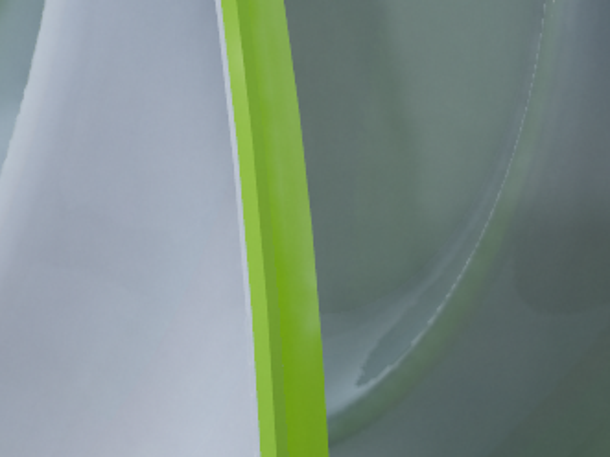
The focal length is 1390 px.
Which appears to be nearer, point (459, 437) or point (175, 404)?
point (175, 404)

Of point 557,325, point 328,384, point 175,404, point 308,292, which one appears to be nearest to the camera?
point 308,292

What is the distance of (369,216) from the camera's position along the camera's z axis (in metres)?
0.230

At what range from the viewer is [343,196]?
0.767 feet

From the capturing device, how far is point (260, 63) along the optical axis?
0.102 metres

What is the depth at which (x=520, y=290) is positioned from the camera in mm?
186

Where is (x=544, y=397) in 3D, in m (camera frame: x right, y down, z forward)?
(0.034, 0.024, 0.198)

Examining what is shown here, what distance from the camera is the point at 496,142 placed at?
21.0 cm

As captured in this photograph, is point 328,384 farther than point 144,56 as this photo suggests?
Yes

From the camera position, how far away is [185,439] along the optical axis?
0.468 feet

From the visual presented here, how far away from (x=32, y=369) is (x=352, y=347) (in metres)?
0.096

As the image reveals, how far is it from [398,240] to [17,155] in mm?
107

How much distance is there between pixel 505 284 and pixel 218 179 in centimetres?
6.4

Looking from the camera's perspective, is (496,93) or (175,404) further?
(496,93)

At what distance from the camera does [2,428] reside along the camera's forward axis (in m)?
0.143

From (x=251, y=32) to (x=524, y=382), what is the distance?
10.8 centimetres

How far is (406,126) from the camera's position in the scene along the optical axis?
8.80 inches

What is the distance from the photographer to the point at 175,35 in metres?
0.127

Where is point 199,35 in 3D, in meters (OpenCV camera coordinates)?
(-0.010, -0.018, 0.127)

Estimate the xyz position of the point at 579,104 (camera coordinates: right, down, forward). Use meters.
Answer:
(0.035, -0.016, 0.177)

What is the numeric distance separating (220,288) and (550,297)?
0.066 metres

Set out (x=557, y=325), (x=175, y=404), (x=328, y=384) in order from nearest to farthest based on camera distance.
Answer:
(x=175, y=404)
(x=557, y=325)
(x=328, y=384)
